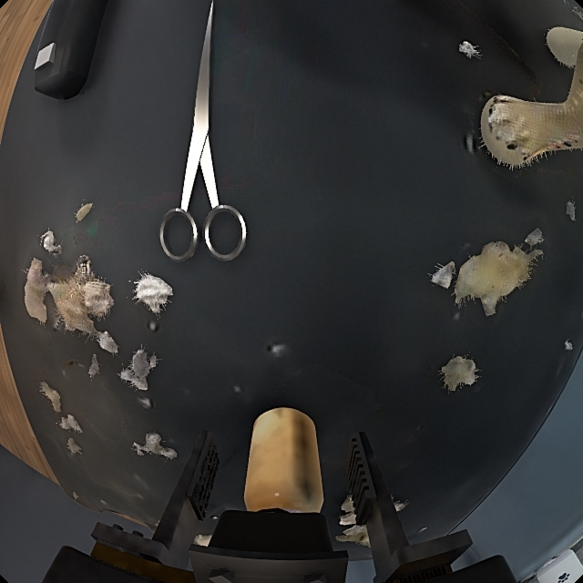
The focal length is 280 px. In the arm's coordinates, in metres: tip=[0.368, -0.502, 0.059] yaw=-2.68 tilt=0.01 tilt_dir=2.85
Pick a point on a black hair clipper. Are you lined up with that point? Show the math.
Black hair clipper: at (66, 66)
Where the gripper would land: (284, 393)
Gap right in the image ≈ -0.125 m
Gap up in the image ≈ 0.209 m
Image right, in the arm's axes = (cos(yaw), sin(yaw)) = (cos(-2.68), sin(-2.68)) = (-0.895, -0.445)
Image up, in the arm's axes = (-sin(yaw), cos(yaw)) = (0.445, -0.895)
Move = gap right × image right + gap up × image up = -0.125 × (-0.895, -0.445) + 0.209 × (0.445, -0.895) = (0.205, -0.131) m
Target = tip + move = (0.368, -0.502) + (0.205, -0.131) = (0.573, -0.633) m
Distance to move = √(0.205² + (-0.131)²) = 0.243 m
Lined up (within 0.02 m)? 0.243 ≥ 0.02, so no
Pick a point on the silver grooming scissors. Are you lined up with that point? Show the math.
Silver grooming scissors: at (199, 124)
Where the gripper would land: (284, 393)
Gap right in the image ≈ -0.043 m
Gap up in the image ≈ 0.158 m
Image right, in the arm's axes = (cos(yaw), sin(yaw)) = (cos(-2.68), sin(-2.68)) = (-0.895, -0.445)
Image up, in the arm's axes = (-sin(yaw), cos(yaw)) = (0.445, -0.895)
Move = gap right × image right + gap up × image up = -0.043 × (-0.895, -0.445) + 0.158 × (0.445, -0.895) = (0.109, -0.122) m
Target = tip + move = (0.368, -0.502) + (0.109, -0.122) = (0.477, -0.624) m
Distance to move = √(0.109² + (-0.122)²) = 0.164 m
Lined up (within 0.02 m)? 0.164 ≥ 0.02, so no
